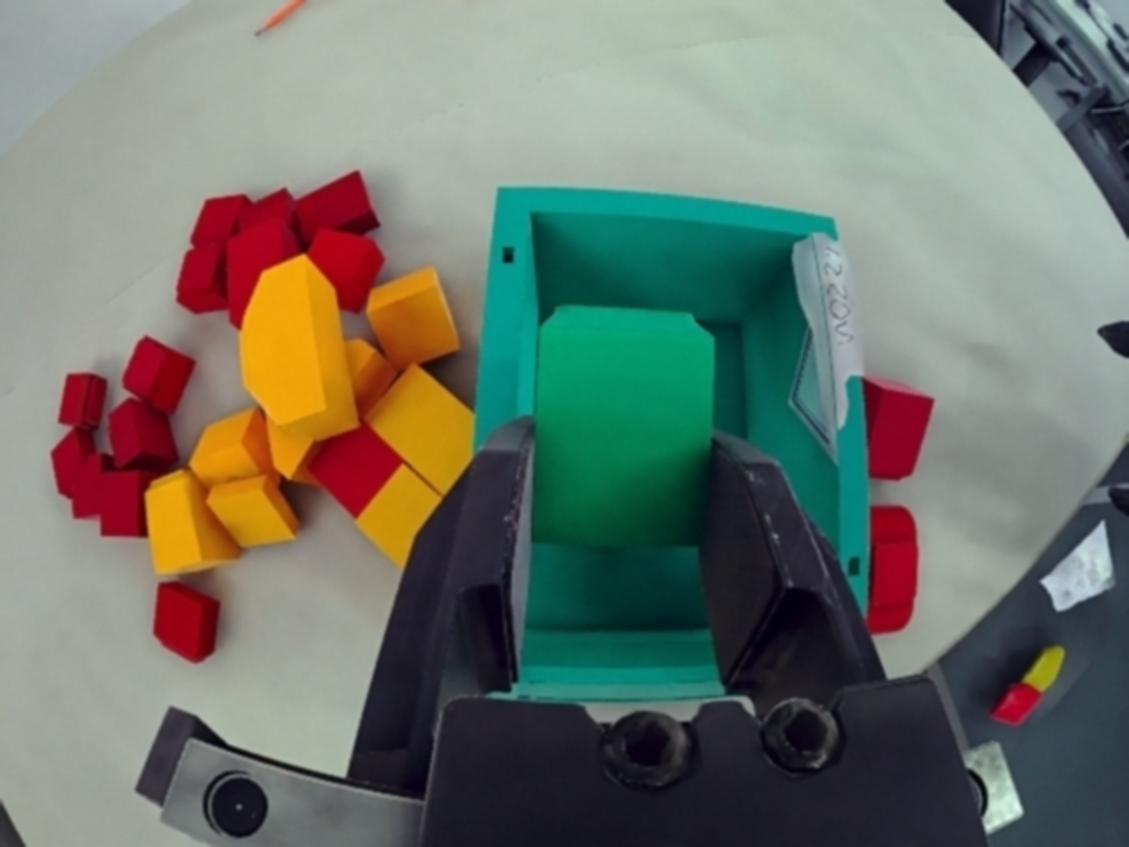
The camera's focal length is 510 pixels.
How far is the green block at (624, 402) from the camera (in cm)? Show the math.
Physical span ~ 4.2 cm
Endpoints: (618, 544), (628, 309)
Span in pixels = sqrt((628 - 618)**2 + (544 - 309)**2) = 235 px
Distance = focal length * physical span / span in pixels = 510 * 4.2 / 235 = 9.1 cm
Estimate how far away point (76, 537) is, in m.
0.205
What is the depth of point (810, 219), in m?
0.155
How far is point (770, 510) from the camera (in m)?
0.066
